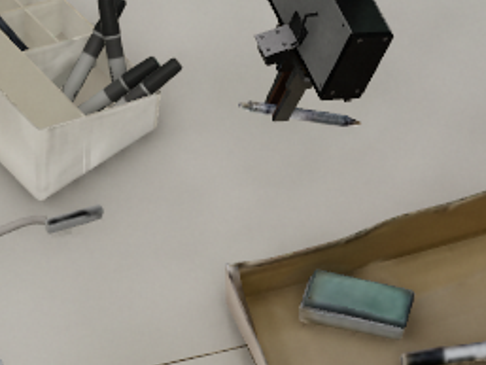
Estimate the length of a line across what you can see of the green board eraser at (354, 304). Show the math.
Real size ~ 10.3 cm
Endpoints: (304, 294), (408, 316)
Apparent size = sqrt((408 - 304)**2 + (316 - 294)**2) = 106 px
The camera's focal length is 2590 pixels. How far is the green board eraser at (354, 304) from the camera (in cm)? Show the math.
Depth = focal length * real size / apparent size = 2590 * 10.3 / 106 = 251.7 cm
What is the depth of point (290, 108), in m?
2.445
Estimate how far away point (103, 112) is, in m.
2.609
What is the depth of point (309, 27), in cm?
236.5
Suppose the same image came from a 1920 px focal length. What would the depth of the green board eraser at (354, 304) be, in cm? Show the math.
Depth = focal length * real size / apparent size = 1920 * 10.3 / 106 = 186.6 cm
